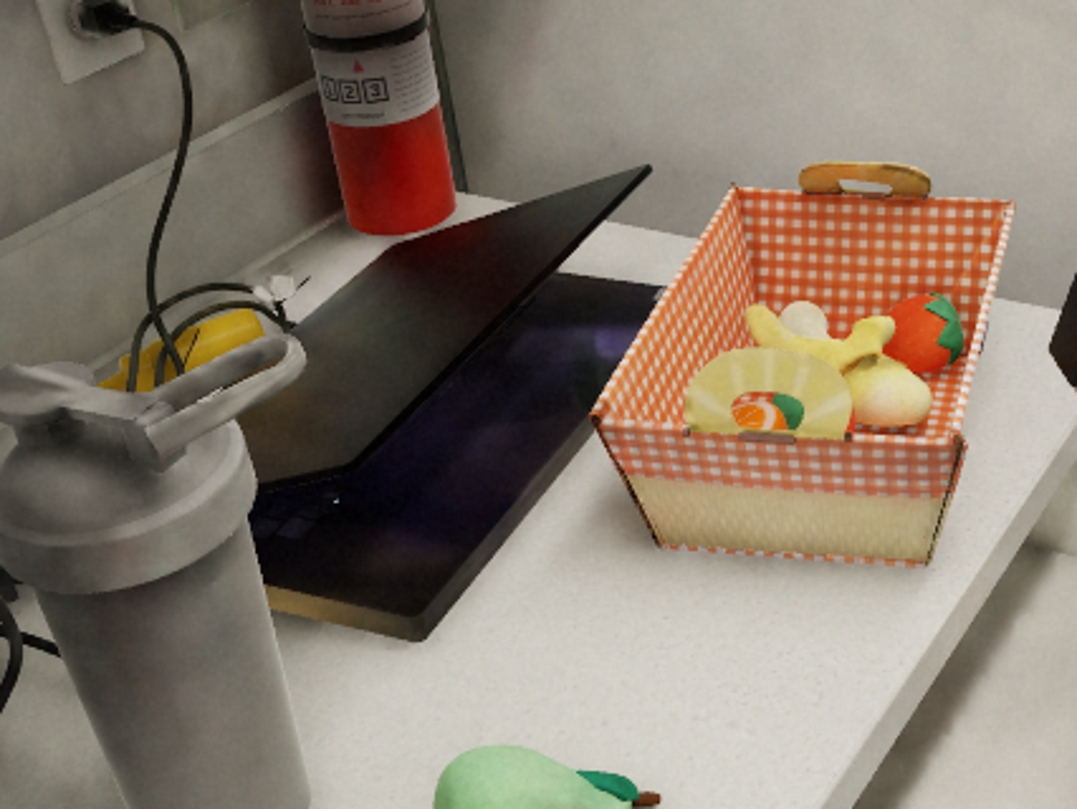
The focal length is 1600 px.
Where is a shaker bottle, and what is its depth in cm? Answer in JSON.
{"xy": [180, 721], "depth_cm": 63.3}
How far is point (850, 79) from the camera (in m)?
1.121
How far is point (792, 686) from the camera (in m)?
0.761
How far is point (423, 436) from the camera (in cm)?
93.8
